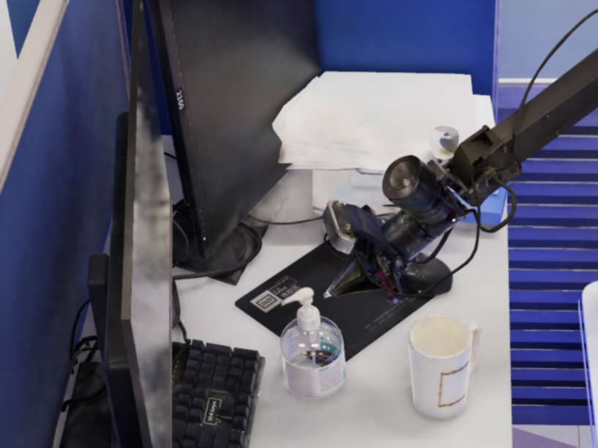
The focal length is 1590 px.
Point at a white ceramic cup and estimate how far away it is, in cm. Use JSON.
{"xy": [457, 348], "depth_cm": 211.8}
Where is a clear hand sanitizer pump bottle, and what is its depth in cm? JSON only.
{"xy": [323, 371], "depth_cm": 210.9}
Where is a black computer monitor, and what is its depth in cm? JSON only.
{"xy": [129, 359], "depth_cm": 159.7}
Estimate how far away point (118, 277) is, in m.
1.811
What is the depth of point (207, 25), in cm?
218.5
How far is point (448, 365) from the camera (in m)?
2.042
